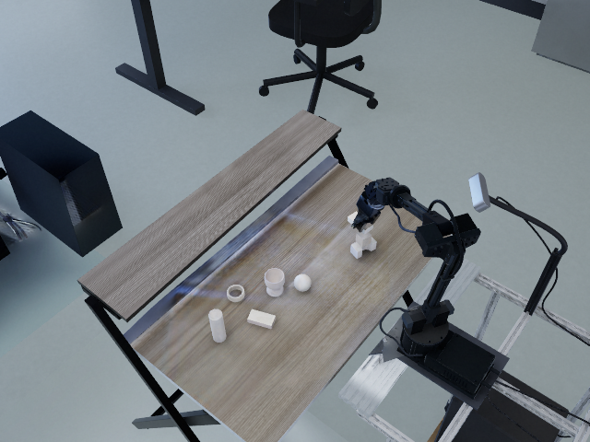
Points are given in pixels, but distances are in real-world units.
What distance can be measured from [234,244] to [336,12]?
175.5 cm

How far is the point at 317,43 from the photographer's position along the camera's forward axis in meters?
2.764

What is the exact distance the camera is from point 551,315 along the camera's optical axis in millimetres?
1419

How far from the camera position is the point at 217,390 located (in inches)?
49.96

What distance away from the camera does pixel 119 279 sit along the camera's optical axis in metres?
1.307

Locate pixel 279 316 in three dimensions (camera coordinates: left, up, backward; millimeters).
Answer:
(36, -225, -1398)

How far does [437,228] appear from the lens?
1.044 meters

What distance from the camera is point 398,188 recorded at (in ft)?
3.948

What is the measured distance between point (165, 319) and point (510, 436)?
88.6cm

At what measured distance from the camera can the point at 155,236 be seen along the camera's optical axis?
1.393m

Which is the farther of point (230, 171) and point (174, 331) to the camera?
point (230, 171)

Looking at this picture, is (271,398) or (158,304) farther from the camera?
(158,304)

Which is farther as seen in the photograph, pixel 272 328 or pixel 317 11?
pixel 317 11

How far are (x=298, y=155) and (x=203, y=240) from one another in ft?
1.235

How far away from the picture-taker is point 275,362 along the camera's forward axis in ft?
4.313

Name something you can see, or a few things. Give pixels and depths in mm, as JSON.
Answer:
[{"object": "light wooden cylinder", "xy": [217, 317], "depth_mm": 1288}, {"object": "flat wooden block", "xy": [258, 317], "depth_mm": 1379}, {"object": "light wooden egg cup", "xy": [271, 274], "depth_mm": 1431}]

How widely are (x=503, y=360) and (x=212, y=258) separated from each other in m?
0.733

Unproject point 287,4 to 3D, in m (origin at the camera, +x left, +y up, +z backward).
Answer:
(0.039, 1.078, -2.943)
